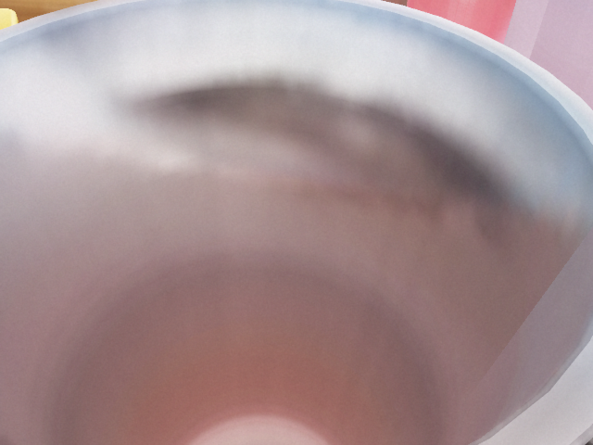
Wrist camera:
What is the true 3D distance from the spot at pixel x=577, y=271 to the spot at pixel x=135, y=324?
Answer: The spot at pixel x=577, y=271 and the spot at pixel x=135, y=324 sit about 87mm from each other.
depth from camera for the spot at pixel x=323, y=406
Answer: The spot at pixel x=323, y=406 is at a depth of 145mm.
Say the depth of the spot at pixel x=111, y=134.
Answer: The camera sees the spot at pixel x=111, y=134 at a depth of 89mm.
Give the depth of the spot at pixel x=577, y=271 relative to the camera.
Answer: Seen from the camera, the spot at pixel x=577, y=271 lies at a depth of 53mm.
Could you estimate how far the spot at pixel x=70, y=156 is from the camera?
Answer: The distance between the lens and the spot at pixel x=70, y=156 is 85mm.
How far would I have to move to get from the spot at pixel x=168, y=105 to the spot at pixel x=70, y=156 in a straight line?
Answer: The distance from the spot at pixel x=168, y=105 to the spot at pixel x=70, y=156 is 18mm.
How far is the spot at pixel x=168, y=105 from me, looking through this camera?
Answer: The range from the camera to the spot at pixel x=168, y=105 is 91mm.
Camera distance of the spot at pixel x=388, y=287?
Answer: The z-distance from the camera to the spot at pixel x=388, y=287 is 106mm.
